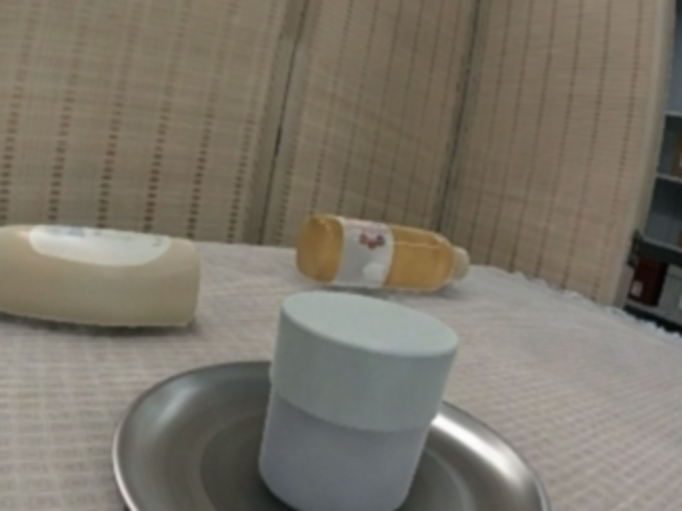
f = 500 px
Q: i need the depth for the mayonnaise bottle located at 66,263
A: 21.7 cm
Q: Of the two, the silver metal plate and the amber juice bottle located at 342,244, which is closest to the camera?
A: The silver metal plate
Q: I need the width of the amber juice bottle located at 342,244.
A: 5.8 cm
